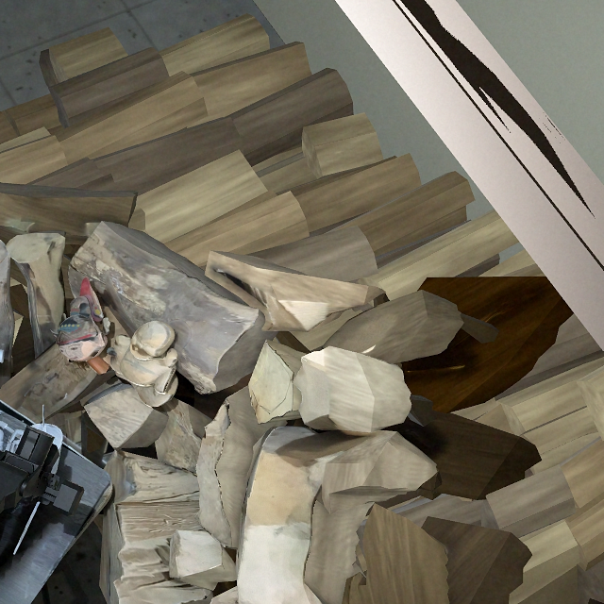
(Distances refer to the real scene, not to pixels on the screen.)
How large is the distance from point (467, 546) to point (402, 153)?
1.562 m

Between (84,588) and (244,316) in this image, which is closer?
(244,316)

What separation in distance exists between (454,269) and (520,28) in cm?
56.2

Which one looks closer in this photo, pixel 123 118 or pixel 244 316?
pixel 244 316

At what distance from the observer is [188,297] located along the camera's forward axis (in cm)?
442.7

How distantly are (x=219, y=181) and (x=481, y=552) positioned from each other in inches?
51.49

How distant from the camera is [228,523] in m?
4.382

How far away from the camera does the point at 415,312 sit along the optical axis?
439.4cm

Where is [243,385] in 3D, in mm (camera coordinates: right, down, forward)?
(-122, 173, 4603)

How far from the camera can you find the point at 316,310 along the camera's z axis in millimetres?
4404

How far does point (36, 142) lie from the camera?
513.0 cm

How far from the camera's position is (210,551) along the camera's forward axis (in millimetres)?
4375

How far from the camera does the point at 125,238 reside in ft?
14.979

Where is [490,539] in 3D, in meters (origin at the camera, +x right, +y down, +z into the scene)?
(0.372, 0.469, 4.395)

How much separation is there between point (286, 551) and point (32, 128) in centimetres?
168.9

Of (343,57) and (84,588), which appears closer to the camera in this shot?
(84,588)

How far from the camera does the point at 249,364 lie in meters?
4.436
